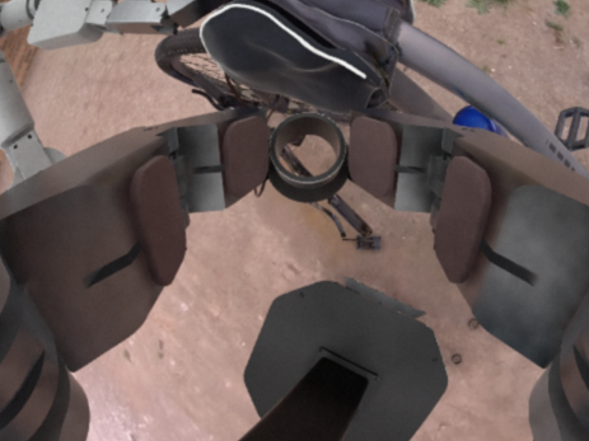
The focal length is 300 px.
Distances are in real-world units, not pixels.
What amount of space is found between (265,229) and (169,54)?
2.409ft

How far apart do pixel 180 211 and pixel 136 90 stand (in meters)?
1.875

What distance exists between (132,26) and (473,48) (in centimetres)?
109.8

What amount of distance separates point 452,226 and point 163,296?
1470 mm

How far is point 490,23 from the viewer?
80.4 cm

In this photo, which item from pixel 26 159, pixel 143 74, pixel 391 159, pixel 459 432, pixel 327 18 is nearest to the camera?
pixel 391 159

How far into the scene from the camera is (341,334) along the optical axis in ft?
2.375

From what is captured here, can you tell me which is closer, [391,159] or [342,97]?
[391,159]

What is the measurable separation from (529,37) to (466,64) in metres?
1.008

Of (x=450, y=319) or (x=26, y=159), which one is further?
(x=450, y=319)

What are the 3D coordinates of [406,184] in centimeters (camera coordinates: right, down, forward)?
(4.1, -1.3, 10.5)

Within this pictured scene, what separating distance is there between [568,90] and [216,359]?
175.2 cm

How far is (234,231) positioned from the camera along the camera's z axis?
118.5cm

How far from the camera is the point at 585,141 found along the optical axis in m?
0.342

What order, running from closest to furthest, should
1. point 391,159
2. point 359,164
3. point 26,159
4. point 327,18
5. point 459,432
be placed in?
point 391,159, point 359,164, point 327,18, point 26,159, point 459,432

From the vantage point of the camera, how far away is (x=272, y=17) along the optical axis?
0.196m

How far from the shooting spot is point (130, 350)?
1435 millimetres

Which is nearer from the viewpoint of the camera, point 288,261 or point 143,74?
point 288,261

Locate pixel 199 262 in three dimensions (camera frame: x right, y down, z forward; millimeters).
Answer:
(-408, 179, 1245)

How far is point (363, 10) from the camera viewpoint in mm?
232

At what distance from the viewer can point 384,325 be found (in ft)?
2.238

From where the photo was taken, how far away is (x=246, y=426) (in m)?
1.126

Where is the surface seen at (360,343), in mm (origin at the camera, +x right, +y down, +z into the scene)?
(164, 308, 703)
